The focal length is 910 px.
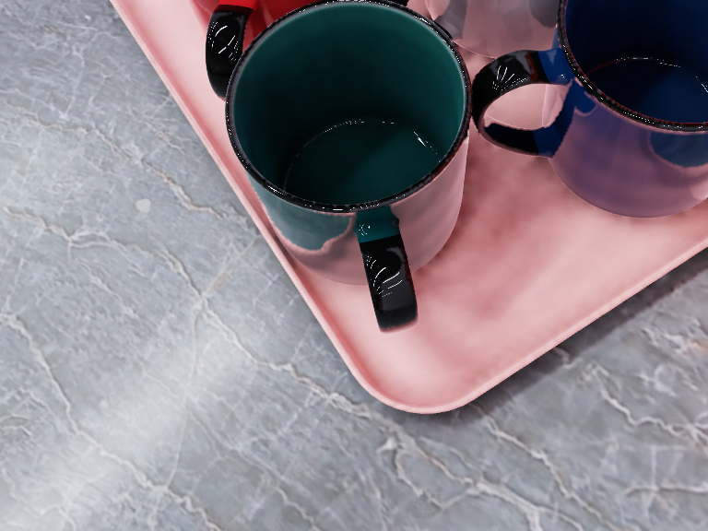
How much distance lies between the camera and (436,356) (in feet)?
1.23

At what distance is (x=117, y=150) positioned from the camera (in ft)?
1.41

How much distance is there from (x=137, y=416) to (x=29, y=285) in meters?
0.08

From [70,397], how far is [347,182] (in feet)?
0.49

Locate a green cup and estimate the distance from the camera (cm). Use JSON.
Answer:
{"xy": [356, 160], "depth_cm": 40.4}

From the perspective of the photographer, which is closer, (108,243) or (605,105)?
(605,105)

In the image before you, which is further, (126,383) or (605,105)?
(126,383)

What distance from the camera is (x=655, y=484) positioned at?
0.35 m

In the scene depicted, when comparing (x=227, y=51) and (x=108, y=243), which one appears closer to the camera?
(x=227, y=51)

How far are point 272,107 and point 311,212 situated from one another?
71 mm

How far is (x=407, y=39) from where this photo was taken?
0.35 meters

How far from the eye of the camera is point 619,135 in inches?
12.90

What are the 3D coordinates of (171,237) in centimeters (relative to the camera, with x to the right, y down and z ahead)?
(-8.3, -1.3, 41.0)

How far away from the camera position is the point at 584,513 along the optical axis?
351mm

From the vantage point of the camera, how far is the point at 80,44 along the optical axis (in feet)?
1.49

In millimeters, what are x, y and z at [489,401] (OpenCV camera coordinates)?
(56, 56, 370)

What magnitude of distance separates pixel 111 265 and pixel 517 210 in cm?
18.3

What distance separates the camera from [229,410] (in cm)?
37.9
